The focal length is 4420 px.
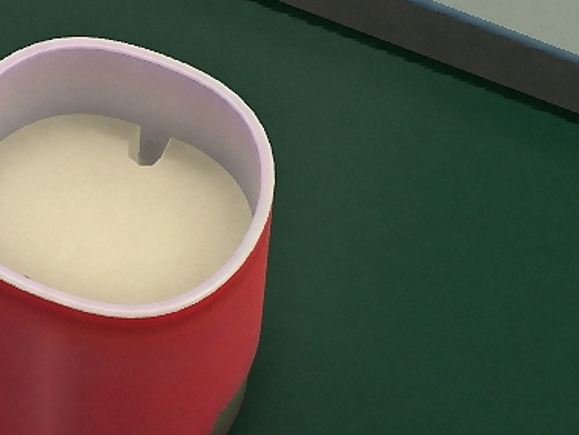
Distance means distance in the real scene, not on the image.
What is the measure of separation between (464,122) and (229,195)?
4.2 centimetres

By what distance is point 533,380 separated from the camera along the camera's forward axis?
42.6cm

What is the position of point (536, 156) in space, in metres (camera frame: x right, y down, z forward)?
(0.024, -0.006, 0.439)

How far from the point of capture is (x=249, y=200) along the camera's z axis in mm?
405

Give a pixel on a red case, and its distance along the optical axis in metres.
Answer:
[140, 286], 0.401 metres

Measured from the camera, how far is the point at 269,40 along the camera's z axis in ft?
1.457

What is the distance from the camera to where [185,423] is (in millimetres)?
407

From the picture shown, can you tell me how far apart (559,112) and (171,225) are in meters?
0.054

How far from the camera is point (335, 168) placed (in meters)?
0.437

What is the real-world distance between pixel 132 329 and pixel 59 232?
0.019m

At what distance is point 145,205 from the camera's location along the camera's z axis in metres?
0.405

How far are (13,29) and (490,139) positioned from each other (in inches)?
1.93

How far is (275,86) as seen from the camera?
0.441 meters

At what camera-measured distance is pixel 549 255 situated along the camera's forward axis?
1.421 feet

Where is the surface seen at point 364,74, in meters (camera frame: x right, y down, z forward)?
(0.008, -0.014, 0.443)
